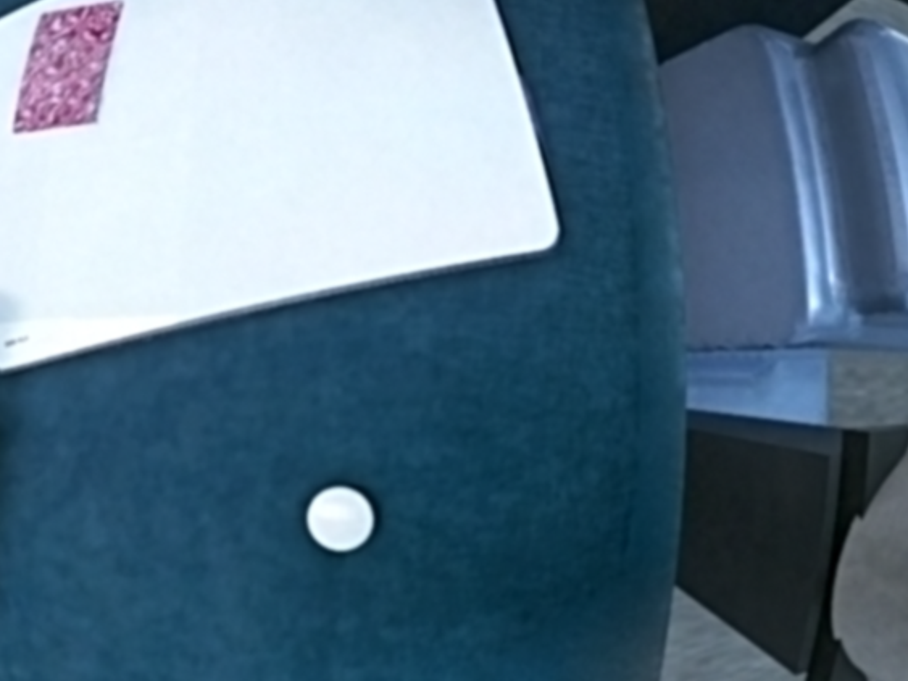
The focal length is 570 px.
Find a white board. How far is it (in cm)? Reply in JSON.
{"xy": [244, 118], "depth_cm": 24.4}
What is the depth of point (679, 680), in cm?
101.5
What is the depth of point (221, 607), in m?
0.258
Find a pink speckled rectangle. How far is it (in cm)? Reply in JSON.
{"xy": [70, 76], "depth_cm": 24.2}
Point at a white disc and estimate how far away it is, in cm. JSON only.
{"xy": [352, 512], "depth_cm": 24.4}
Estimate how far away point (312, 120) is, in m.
0.245
